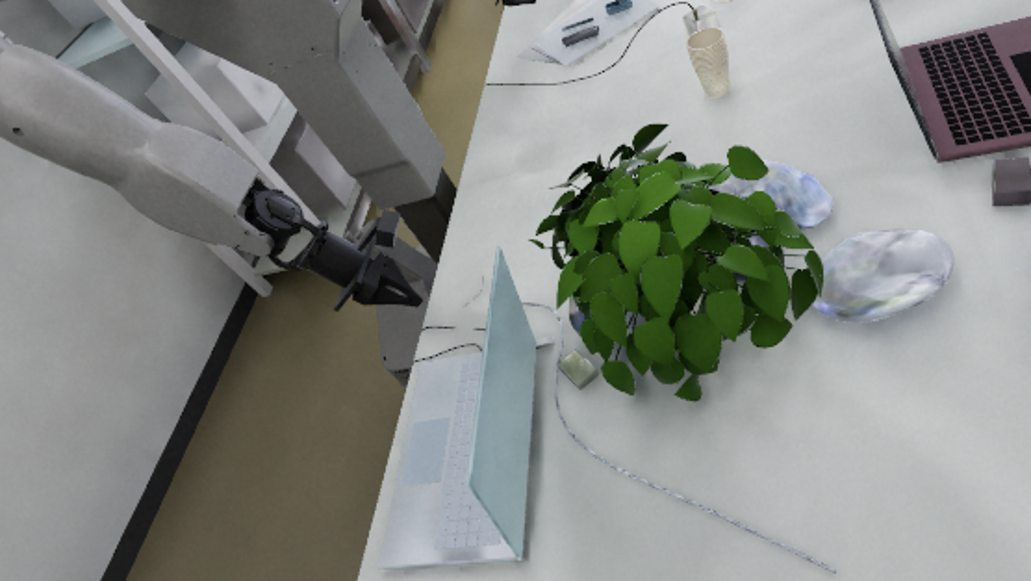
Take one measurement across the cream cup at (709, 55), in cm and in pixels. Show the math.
True size ≈ 14.3 cm
Edge pixels: (702, 29), (721, 96)
Size in pixels = √((721 − 702)² + (96 − 29)²) = 70 px
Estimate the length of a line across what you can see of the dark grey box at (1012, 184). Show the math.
True size ≈ 7.5 cm
Edge pixels: (1012, 158), (1012, 206)
Size in pixels = 206 − 158 = 48 px
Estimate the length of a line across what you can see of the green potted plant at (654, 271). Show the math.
True size ≈ 32.8 cm
Edge pixels: (582, 321), (767, 194)
Size in pixels = √((767 − 582)² + (321 − 194)²) = 224 px
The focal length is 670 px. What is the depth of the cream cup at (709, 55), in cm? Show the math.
Distance = focal length × true size / size in pixels = 670 × 14.3 / 70 = 136.9 cm
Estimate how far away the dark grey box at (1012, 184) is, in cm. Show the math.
Distance = focal length × true size / size in pixels = 670 × 7.5 / 48 = 104.7 cm
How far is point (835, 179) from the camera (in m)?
1.166
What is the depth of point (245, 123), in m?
2.572
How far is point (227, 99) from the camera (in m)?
2.493
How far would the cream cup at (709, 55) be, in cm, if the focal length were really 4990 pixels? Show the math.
Distance = focal length × true size / size in pixels = 4990 × 14.3 / 70 = 1019.4 cm
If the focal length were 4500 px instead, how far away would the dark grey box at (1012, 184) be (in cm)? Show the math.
Distance = focal length × true size / size in pixels = 4500 × 7.5 / 48 = 703.1 cm
